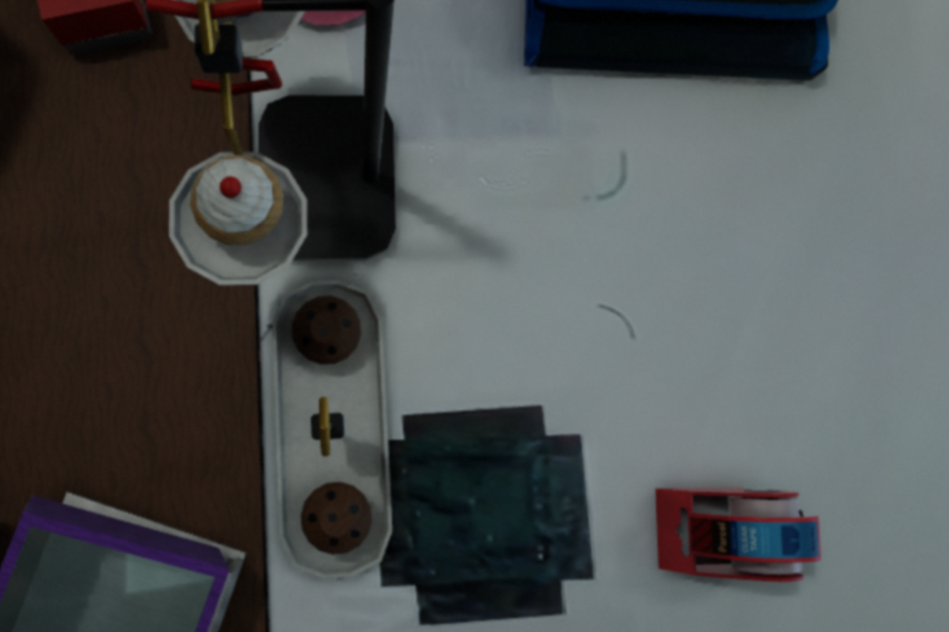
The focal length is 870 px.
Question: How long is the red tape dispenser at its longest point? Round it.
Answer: Around 0.11 m

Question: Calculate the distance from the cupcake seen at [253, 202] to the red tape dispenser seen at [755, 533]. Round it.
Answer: Around 0.39 m

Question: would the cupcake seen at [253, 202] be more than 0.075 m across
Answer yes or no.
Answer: No

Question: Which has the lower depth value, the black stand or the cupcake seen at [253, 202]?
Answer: The cupcake

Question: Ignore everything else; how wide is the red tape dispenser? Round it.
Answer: Around 0.06 m

